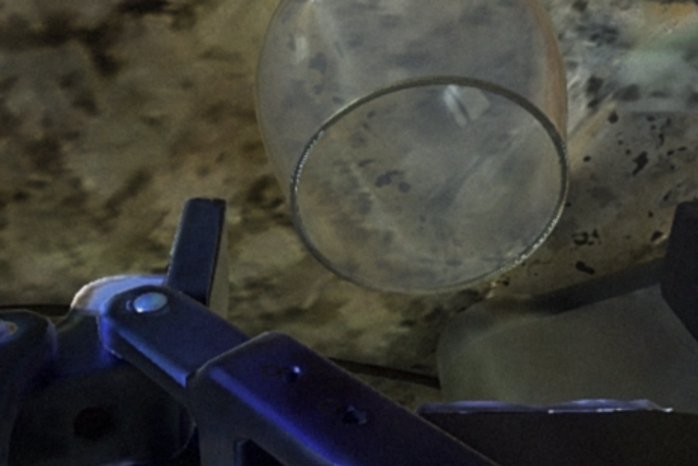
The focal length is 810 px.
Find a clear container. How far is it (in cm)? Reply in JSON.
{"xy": [406, 174], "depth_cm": 26.5}
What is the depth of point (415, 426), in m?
0.082
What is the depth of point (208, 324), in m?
0.105
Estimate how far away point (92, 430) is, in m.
0.107
